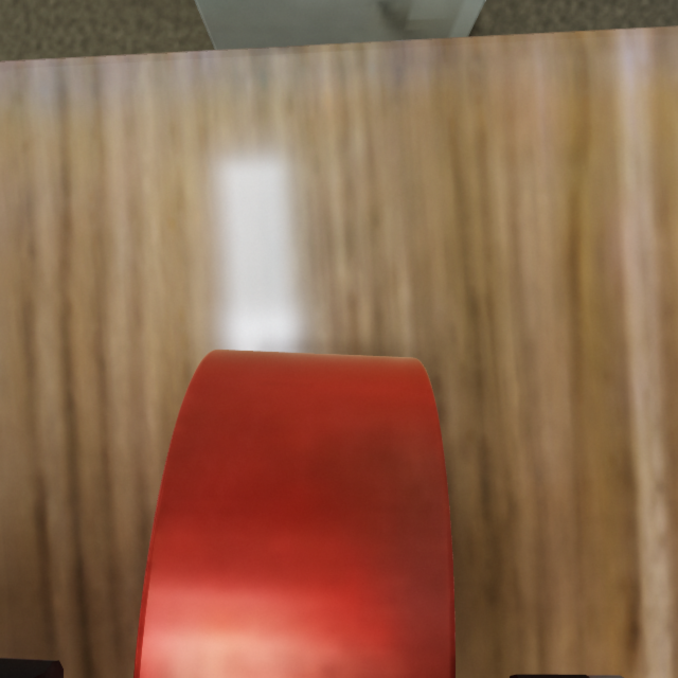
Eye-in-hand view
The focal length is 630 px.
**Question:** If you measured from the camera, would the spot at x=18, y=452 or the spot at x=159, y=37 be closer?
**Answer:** the spot at x=18, y=452

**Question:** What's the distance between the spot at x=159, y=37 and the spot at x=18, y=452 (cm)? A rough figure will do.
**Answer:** about 102 centimeters

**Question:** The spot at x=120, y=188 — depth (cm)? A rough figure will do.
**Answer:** about 17 centimeters

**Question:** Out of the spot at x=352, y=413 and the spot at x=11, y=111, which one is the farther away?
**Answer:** the spot at x=11, y=111

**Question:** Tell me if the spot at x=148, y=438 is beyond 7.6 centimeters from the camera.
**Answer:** yes

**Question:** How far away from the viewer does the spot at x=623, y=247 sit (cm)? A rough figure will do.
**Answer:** about 17 centimeters

